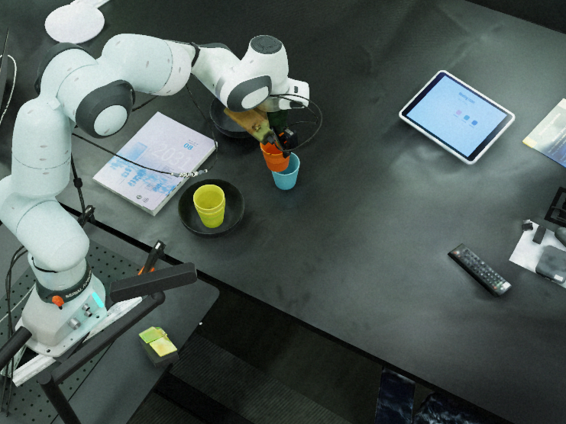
Give me the range from the camera to the tablet located at [444, 97].
Options: 239 cm | 143 cm
-> 239 cm
Give me the range from the camera to the white round paddle board located at [76, 15].
Options: 190 cm | 270 cm | 544 cm | 383 cm
-> 270 cm
Give me the range from the camera to the yellow cup located at [215, 194].
Options: 155 cm | 108 cm | 222 cm
-> 222 cm
Give me the range from the camera to pixel [111, 149].
Options: 240 cm | 354 cm | 522 cm | 768 cm
-> 240 cm
Give me the range from the camera to pixel [297, 213].
Options: 124 cm | 68 cm | 227 cm
-> 227 cm
Give me the range from the camera to pixel [112, 201].
Options: 113 cm | 960 cm | 230 cm | 470 cm
-> 230 cm
Tell which is farther away: pixel [486, 25] or pixel [176, 301].
Options: pixel [486, 25] | pixel [176, 301]
-> pixel [486, 25]
